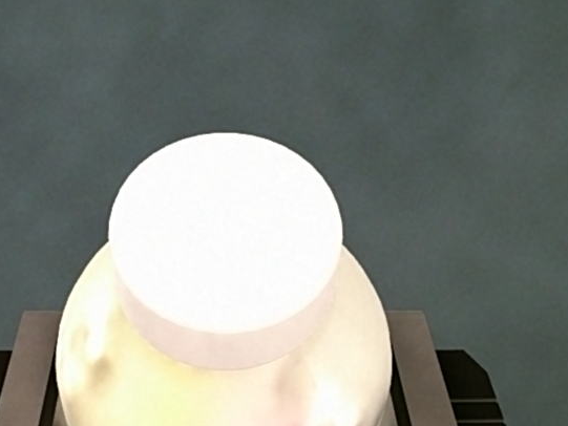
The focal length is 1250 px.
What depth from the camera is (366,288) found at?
0.139 m

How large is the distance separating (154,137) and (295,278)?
0.661 ft

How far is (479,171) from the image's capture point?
30.5 centimetres

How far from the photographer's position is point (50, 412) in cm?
13.8

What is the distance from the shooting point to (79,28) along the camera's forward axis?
1.057 ft

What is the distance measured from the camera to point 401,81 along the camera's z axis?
1.024 feet

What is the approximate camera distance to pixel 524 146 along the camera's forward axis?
1.002 ft

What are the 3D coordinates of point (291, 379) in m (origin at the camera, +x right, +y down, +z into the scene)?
(0.001, 0.017, 0.125)

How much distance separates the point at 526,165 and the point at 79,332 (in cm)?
19.1

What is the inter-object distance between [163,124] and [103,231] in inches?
1.22

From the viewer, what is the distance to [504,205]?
0.302 meters

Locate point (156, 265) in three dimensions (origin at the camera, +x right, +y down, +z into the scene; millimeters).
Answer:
(-12, 5, 116)

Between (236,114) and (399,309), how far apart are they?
0.208 ft

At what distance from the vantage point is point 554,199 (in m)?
0.302

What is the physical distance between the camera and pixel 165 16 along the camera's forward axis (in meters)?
0.321

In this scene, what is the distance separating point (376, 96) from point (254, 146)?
0.191 metres

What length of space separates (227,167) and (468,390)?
4.8cm

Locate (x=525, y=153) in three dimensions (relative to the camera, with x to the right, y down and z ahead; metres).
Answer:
(0.058, -0.014, 0.305)
